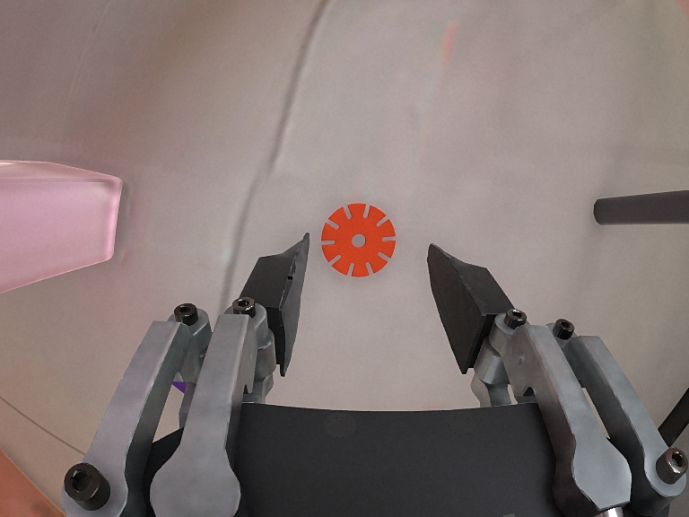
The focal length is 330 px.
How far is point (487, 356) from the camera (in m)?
0.072
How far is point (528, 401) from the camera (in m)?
0.071
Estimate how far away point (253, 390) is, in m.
0.071
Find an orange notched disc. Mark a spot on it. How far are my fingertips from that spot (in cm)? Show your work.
Where the fingertips would meet: at (367, 244), depth ≈ 13.5 cm
Orange notched disc: at (338, 234), depth ≈ 14.3 cm
Forward = object depth - fingertip depth = 14.3 - 13.5 = 0.8 cm
Right of the fingertips ≈ -1.2 cm
Down from the fingertips ≈ -0.5 cm
Distance = √(forward² + right² + down²) = √(0.8² + (-1.2)² + (-0.5)²) = 1.5 cm
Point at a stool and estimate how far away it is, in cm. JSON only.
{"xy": [626, 211], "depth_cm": 12.2}
